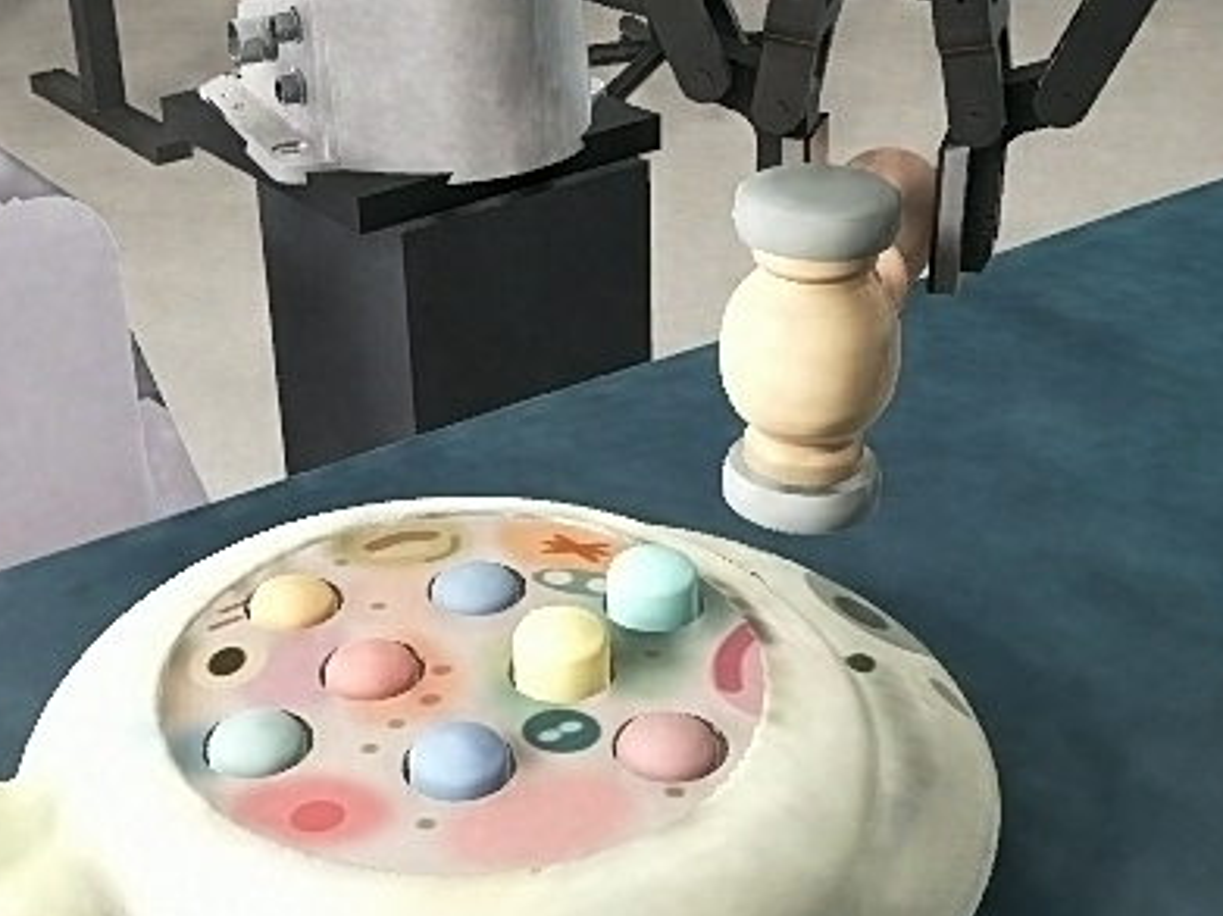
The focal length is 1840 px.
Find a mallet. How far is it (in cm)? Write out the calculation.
Position in the image: (817, 311)
Edges: (800, 534), (838, 166)
Span in the image = sqrt((838 - 800)^2 + (534 - 166)^2) = 370 px
True span: about 7.6 cm
Depth = focal length * true span / span in the image = 1840 * 7.6 / 370 = 37.8 cm
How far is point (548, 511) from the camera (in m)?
0.478
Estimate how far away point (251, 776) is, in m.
0.388
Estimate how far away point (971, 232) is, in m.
0.430
